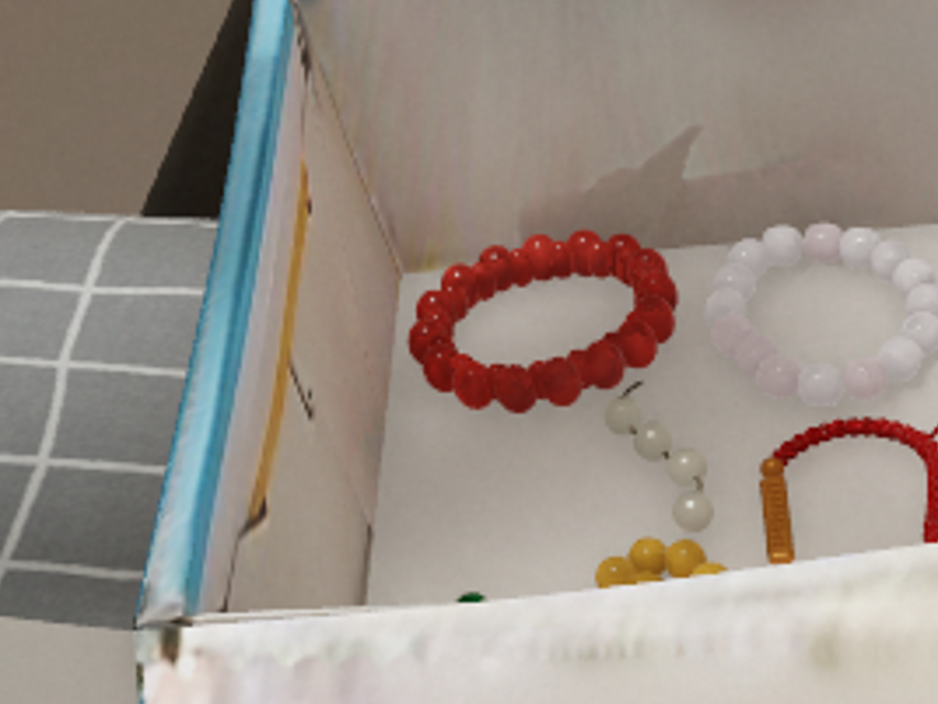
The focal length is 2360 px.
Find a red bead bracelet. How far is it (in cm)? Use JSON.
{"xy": [491, 267], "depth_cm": 71.4}
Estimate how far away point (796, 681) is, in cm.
46.6
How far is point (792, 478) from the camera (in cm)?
64.5
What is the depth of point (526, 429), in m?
0.677
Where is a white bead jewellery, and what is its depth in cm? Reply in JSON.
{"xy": [698, 506], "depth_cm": 63.1}
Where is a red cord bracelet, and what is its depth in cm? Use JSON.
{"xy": [775, 551], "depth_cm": 62.1}
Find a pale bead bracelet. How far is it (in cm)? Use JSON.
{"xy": [918, 288], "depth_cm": 67.8}
